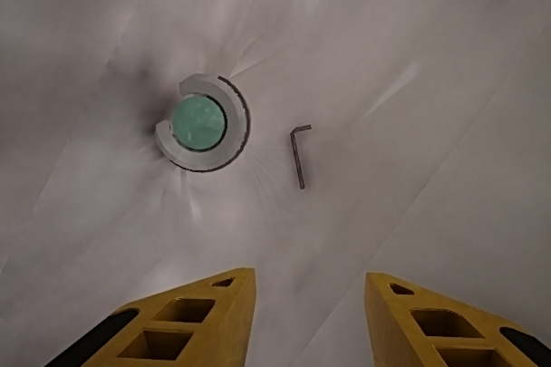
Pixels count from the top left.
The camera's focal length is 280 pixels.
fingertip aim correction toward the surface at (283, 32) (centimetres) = left 2, up 8
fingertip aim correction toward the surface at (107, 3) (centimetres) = left 10, up 9
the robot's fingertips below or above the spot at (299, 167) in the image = below
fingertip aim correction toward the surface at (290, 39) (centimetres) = left 1, up 7
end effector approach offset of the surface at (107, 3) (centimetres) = 8
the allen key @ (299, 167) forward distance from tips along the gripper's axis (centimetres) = 9
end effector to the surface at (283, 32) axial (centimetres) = 11
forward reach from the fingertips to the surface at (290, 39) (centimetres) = 11
